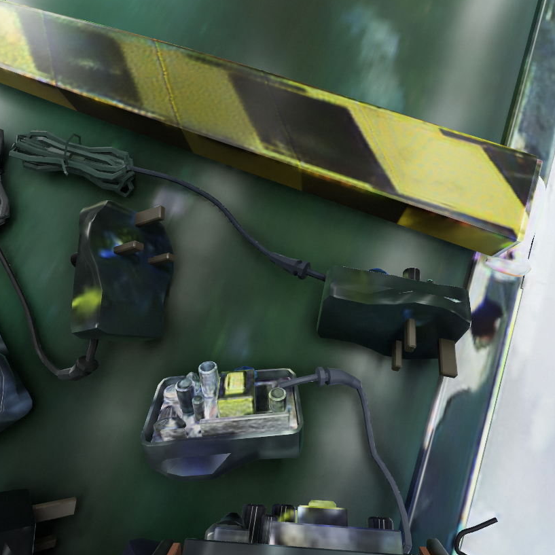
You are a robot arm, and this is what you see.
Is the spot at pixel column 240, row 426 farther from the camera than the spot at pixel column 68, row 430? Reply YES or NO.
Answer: NO
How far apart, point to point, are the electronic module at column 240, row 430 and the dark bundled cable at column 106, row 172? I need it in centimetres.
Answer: 18.5 cm
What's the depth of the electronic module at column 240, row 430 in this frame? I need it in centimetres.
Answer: 15.5 cm
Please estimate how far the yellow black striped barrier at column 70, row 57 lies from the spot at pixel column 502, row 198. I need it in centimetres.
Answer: 28.4 cm
